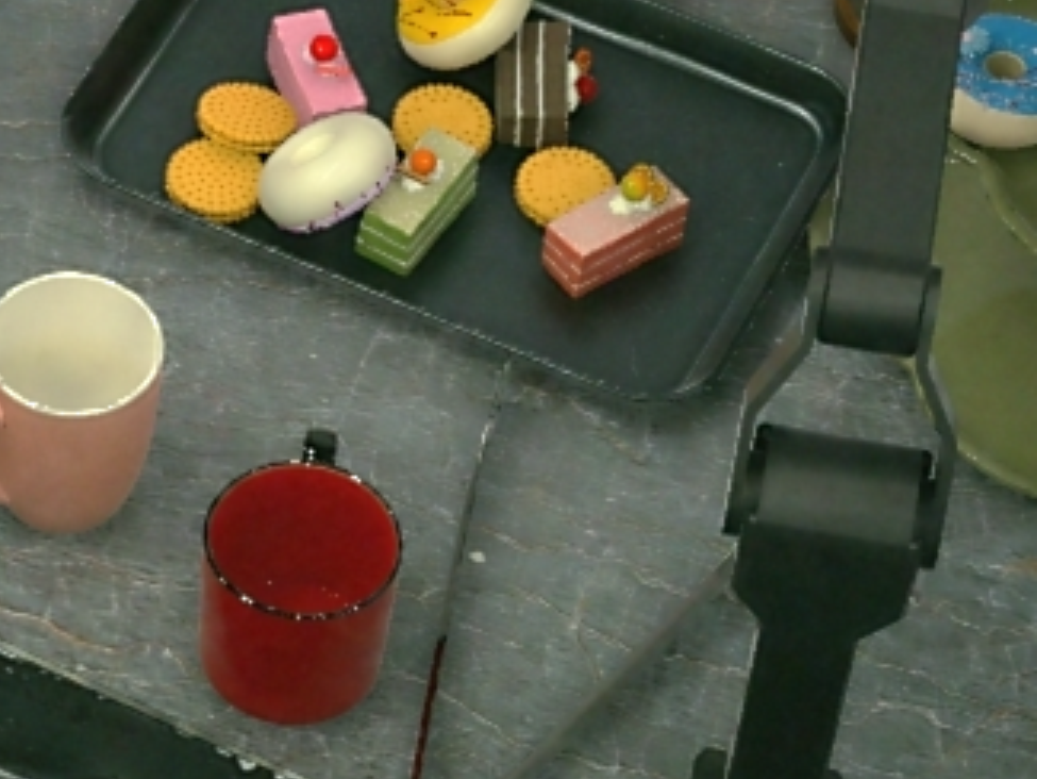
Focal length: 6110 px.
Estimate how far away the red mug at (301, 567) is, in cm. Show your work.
Real span ≈ 13.2 cm
Edges: (296, 724), (307, 428)
Span in pixels = √((307 - 296)² + (724 - 428)²) = 296 px
Depth = focal length × real span / span in pixels = 6110 × 13.2 / 296 = 272.5 cm
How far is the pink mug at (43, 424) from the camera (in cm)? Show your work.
Real span ≈ 11.4 cm
Edges: (4, 504), (114, 284)
Span in pixels = √((114 - 4)² + (504 - 284)²) = 246 px
Depth = focal length × real span / span in pixels = 6110 × 11.4 / 246 = 283.1 cm
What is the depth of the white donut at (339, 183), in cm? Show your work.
Real span ≈ 7.1 cm
Edges: (261, 205), (395, 138)
Span in pixels = √((395 - 261)² + (205 - 138)²) = 150 px
Depth = focal length × real span / span in pixels = 6110 × 7.1 / 150 = 289.2 cm
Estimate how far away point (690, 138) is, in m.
2.98
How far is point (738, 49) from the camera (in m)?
3.00
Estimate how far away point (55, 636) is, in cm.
275.7
